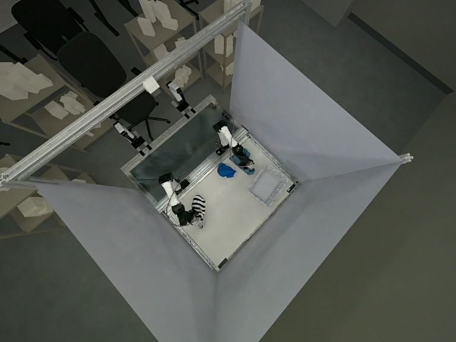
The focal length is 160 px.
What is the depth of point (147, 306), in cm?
65.0
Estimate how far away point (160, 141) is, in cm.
166.9
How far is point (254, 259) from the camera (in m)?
1.150
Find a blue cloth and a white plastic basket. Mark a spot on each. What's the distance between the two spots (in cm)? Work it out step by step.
Blue cloth: at (226, 171), depth ≈ 153.2 cm
White plastic basket: at (259, 190), depth ≈ 161.9 cm
Offset across the image ≈ 38.8 cm
Depth offset = 161.9 − 153.2 = 8.7 cm
Straight-line distance = √(offset across the image² + depth offset²) = √(38.8² + 8.7²) = 39.8 cm
